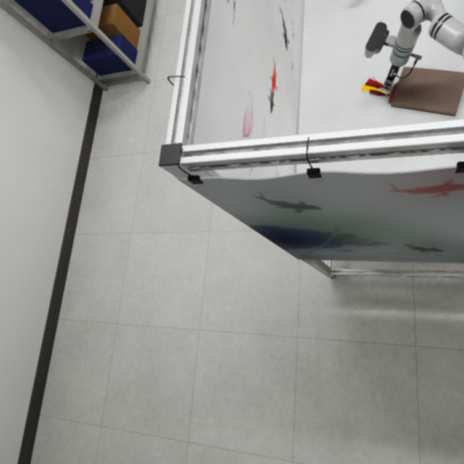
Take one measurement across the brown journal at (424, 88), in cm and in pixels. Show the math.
True size ≈ 21.1 cm
Endpoints: (397, 84), (461, 94)
Size in pixels = √((461 − 397)² + (94 − 84)²) = 65 px
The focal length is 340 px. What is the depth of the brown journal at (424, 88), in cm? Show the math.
Distance = focal length × true size ÷ size in pixels = 340 × 21.1 ÷ 65 = 110.4 cm
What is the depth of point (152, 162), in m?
2.43
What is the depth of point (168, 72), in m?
2.59
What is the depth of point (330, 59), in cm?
132.8
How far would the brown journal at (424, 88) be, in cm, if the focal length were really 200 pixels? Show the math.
Distance = focal length × true size ÷ size in pixels = 200 × 21.1 ÷ 65 = 64.9 cm
